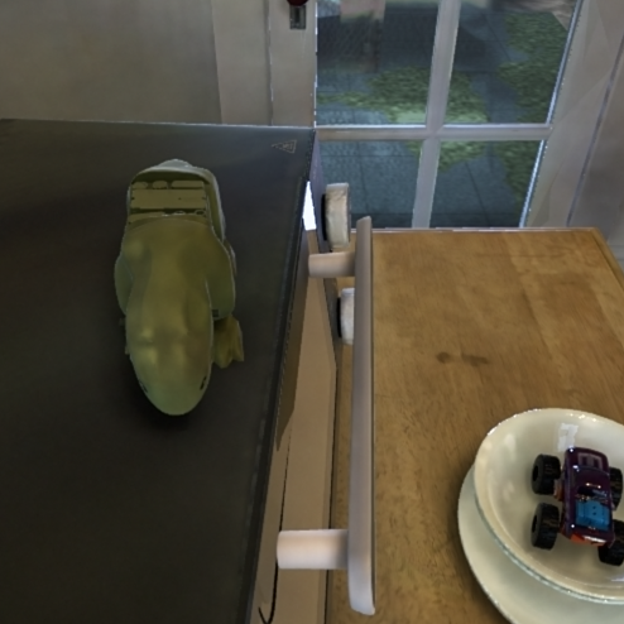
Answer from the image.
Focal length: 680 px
Operator: Tell me how wide the green toy animal is. Report lengths in millimetres.
Robot: 45 mm
Operator: What distance is there between the toy monster truck at (x=580, y=476) and the green toy animal at (x=163, y=277)? Report lengths in millimetres.
Robot: 294 mm
